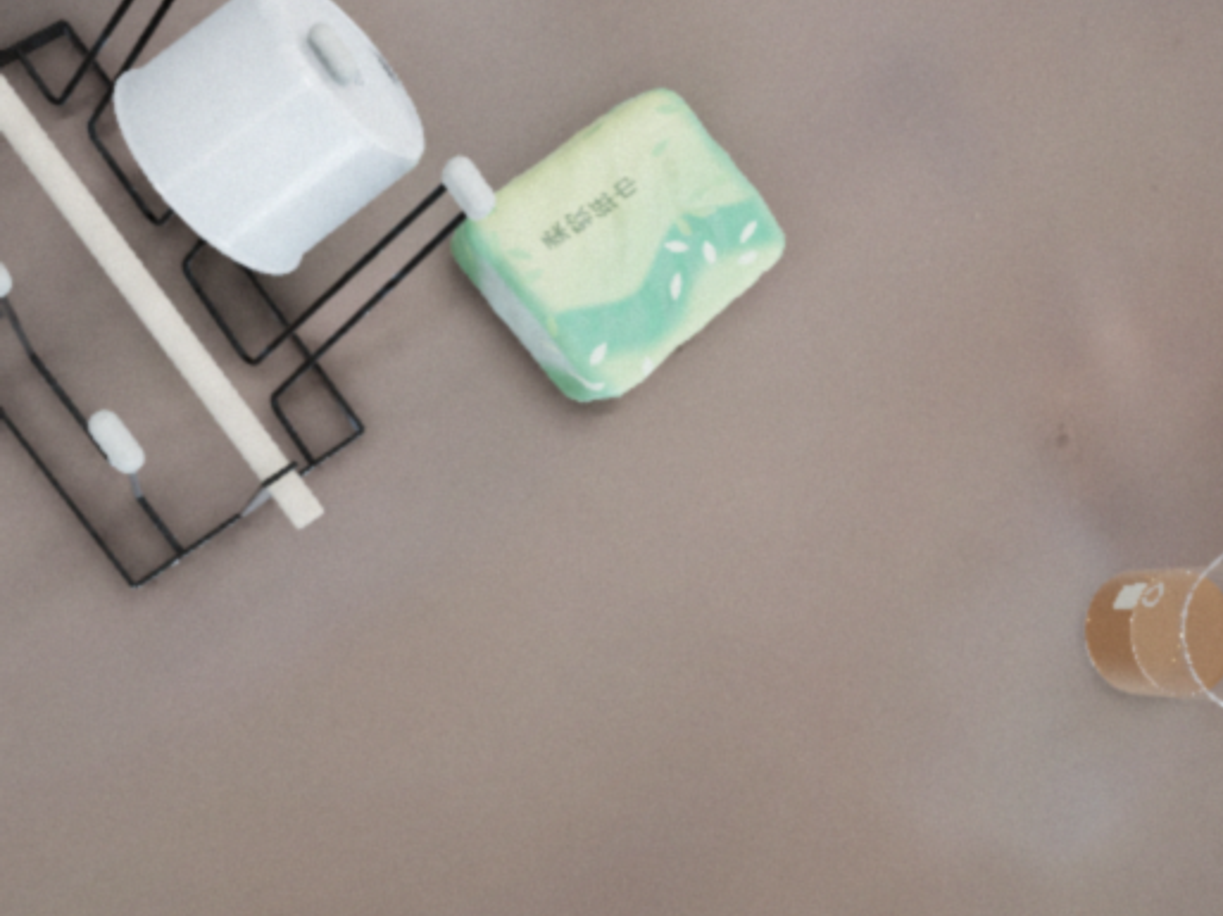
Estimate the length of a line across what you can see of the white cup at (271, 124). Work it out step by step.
Real span ≈ 8.8 cm
Edge pixels: (190, 28), (349, 217)
Span in the image = √((349 − 190)² + (217 − 28)²) = 247 px
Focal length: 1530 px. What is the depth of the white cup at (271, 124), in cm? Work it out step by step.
Depth = focal length × real span / span in the image = 1530 × 8.8 / 247 = 54.5 cm
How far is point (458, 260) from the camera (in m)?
0.739
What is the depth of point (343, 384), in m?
0.723
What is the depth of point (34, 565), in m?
0.665
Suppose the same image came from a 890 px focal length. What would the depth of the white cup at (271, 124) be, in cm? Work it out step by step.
Depth = focal length × real span / span in the image = 890 × 8.8 / 247 = 31.7 cm
